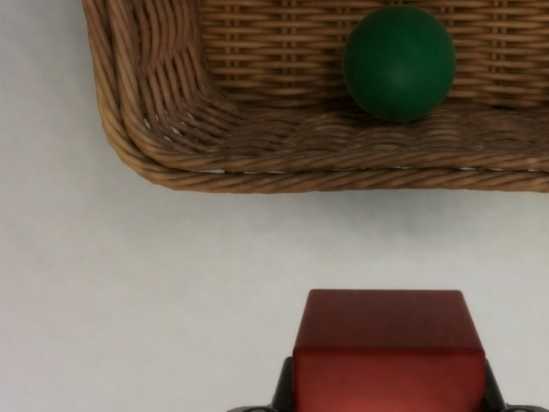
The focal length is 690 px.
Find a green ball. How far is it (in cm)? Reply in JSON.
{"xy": [412, 45], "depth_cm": 24.7}
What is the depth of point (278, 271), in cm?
32.2
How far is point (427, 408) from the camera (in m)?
0.179
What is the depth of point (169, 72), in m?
0.268
